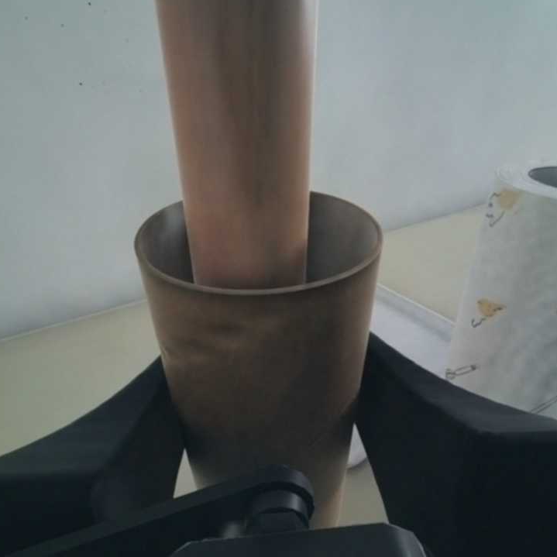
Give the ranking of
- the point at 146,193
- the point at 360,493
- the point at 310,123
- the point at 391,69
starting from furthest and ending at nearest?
the point at 391,69 > the point at 146,193 > the point at 360,493 > the point at 310,123

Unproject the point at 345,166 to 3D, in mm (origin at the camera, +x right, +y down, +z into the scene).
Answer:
(110, -184, 597)

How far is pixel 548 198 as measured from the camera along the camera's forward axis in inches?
6.67

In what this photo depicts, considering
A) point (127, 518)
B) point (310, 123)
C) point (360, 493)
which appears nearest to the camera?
point (127, 518)

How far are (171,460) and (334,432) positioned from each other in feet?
0.142

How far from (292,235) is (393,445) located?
55 millimetres

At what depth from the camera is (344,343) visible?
6.6 cm

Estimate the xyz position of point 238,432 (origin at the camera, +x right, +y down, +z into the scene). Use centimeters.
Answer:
(-0.8, 3.1, 7.2)

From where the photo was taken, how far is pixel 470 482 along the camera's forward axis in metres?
0.056

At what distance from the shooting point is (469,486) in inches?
2.21

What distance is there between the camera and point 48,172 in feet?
1.323

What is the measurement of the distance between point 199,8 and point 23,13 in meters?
0.424

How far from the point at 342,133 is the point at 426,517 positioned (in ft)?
1.870

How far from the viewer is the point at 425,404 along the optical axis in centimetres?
7.0

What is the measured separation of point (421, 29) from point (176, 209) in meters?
0.636

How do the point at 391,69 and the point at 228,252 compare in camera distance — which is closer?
the point at 228,252

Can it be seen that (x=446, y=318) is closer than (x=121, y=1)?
No

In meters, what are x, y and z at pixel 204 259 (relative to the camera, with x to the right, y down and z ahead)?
(-0.015, -0.004, 0.072)

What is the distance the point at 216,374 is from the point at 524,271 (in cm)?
18.8

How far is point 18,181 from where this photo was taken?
394 mm

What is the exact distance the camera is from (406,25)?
0.534 meters

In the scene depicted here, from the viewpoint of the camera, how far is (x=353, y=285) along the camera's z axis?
60mm

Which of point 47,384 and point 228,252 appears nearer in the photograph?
point 228,252
